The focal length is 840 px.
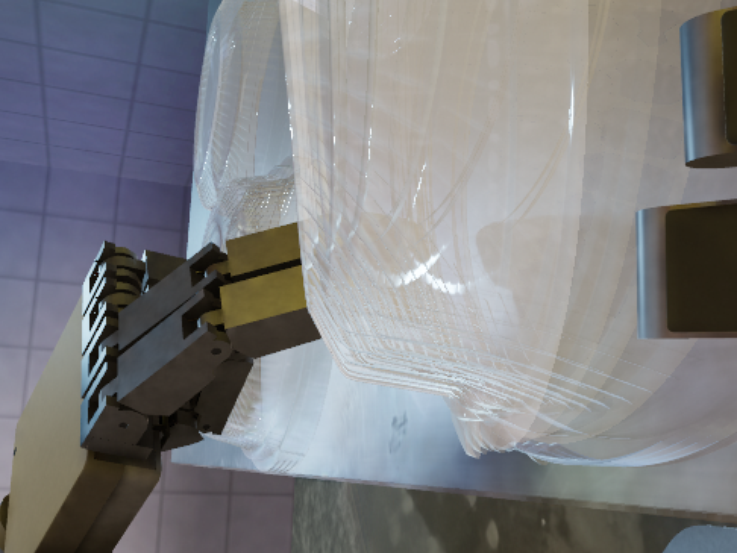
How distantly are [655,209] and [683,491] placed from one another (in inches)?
4.30

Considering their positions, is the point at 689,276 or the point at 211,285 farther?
the point at 211,285

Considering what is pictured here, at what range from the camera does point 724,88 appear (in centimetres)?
13.0

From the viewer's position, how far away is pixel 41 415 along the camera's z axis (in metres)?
0.444

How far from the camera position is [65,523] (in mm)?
371

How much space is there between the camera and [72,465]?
1.205ft

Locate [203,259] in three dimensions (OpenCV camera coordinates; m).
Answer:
(-0.071, -0.007, 0.364)

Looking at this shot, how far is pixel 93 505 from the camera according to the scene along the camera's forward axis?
367mm

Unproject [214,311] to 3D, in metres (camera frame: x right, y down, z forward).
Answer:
(-0.062, 0.014, 0.339)

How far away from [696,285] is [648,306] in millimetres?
10

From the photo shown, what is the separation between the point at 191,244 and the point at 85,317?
99.5 cm

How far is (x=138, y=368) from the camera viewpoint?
34.1cm

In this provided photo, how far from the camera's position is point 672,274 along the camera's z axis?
138 mm

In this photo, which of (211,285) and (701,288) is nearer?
(701,288)

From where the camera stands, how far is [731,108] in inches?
5.05

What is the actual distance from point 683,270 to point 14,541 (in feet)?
1.265

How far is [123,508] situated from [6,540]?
0.335ft

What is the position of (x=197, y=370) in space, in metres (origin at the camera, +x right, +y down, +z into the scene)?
(-0.069, 0.038, 0.336)

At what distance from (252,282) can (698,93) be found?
231 millimetres

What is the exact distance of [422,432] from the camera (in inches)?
15.43

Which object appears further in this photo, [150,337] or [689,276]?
[150,337]
